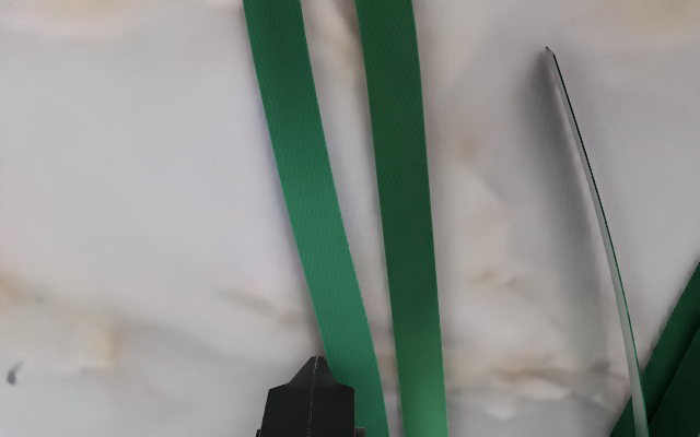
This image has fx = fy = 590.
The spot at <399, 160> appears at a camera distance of 17.4cm.
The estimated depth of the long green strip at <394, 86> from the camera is 16.5cm.
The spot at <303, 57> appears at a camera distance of 16.8cm.
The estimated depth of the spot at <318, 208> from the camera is 18.1cm.
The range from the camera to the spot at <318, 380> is 17.8cm.
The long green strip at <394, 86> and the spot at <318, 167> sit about 3.3cm from each other.
